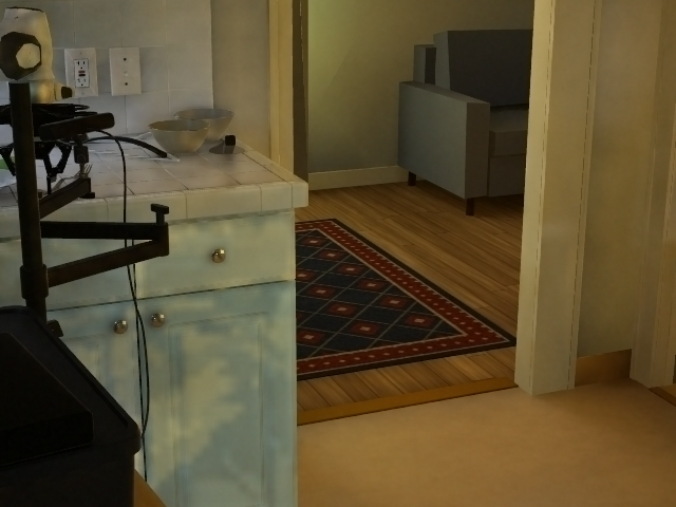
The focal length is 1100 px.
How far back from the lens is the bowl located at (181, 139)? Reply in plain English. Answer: 8 feet or so.
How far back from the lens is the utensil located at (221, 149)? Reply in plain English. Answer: 9 feet or so.
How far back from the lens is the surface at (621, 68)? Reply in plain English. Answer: 11 feet or so.
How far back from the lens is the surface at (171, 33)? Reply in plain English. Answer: 9 feet or so.
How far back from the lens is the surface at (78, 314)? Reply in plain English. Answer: 7 feet or so.
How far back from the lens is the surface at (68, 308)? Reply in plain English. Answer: 7 feet or so.
